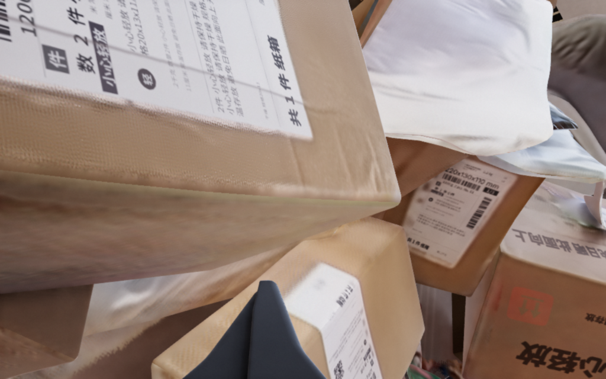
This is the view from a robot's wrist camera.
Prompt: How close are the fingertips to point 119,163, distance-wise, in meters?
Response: 0.043 m away.

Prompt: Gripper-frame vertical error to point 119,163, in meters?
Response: Shift 0.031 m up.

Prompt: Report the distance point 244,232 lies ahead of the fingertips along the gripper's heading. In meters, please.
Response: Still 0.068 m.

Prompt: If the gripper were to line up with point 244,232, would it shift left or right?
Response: The answer is left.

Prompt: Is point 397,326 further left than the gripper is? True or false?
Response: False

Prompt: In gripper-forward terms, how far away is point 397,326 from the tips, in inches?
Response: Still 10.8 in.

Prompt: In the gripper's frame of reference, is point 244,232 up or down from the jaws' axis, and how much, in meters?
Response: Move 0.026 m down.

